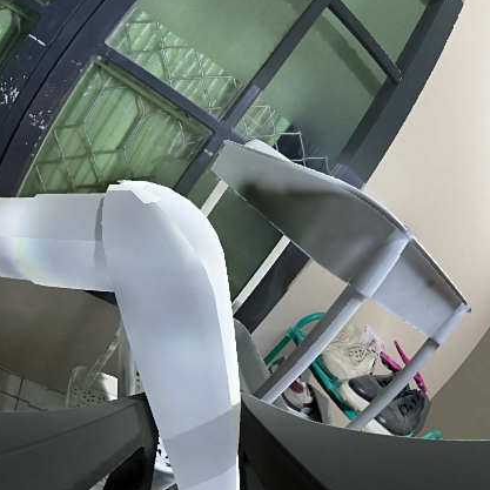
In the camera picture, the jaws need to travel toward the white plastic storage cart @ x=388, y=245 by going up.
Laterally, the white plastic storage cart @ x=388, y=245 lies away from the gripper tips by 12 centimetres right.
Along the gripper's pointing direction, the white plastic storage cart @ x=388, y=245 lies ahead of the fingertips by 12 centimetres.
